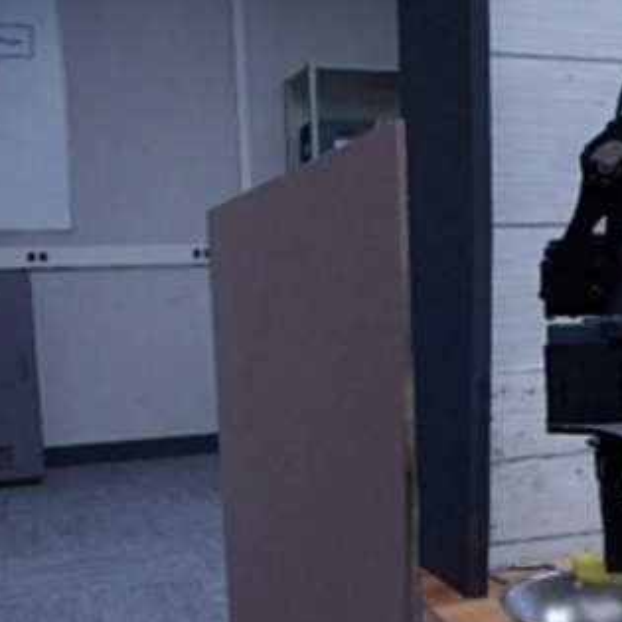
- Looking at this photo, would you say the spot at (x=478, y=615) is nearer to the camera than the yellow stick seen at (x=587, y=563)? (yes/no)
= No.
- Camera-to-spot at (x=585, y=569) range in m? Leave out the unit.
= 0.403
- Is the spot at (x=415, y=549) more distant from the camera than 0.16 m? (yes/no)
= Yes.
